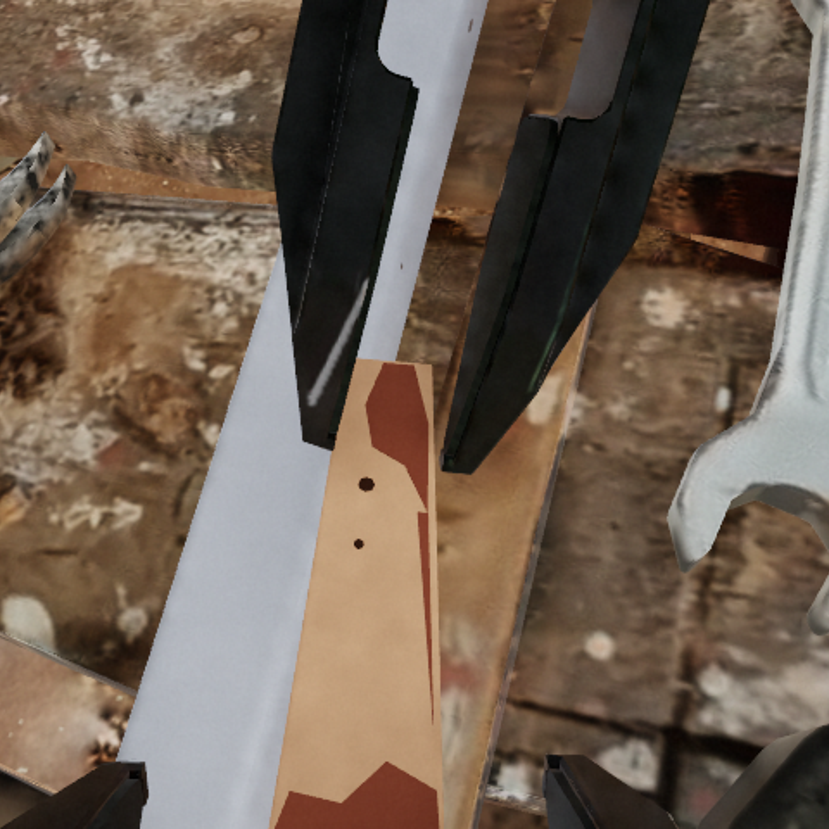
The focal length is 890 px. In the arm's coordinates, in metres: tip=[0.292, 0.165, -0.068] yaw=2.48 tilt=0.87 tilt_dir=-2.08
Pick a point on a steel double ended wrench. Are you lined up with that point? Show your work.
Steel double ended wrench: at (822, 484)
Where the gripper would land if lowered vertically: (361, 774)
Error right in the image ~ 0.089 m
Error up in the image ~ 0.073 m
Image right, in the arm's axes = (cos(yaw), sin(yaw)) = (cos(2.48), sin(2.48)) = (-0.789, 0.614)
Image up, in the arm's axes = (-sin(yaw), cos(yaw)) = (-0.614, -0.789)
Move = error right * image right + error up * image up = 0.089 * (-0.789, 0.614) + 0.073 * (-0.614, -0.789) = (-0.115, -0.003) m
Target = tip + move = (0.292, 0.165) + (-0.115, -0.003) = (0.177, 0.162) m
Length of the move = sqrt((-0.115)**2 + (-0.003)**2) = 0.115 m
Lined up (within 0.02 m)? 0.115 >= 0.02, so no
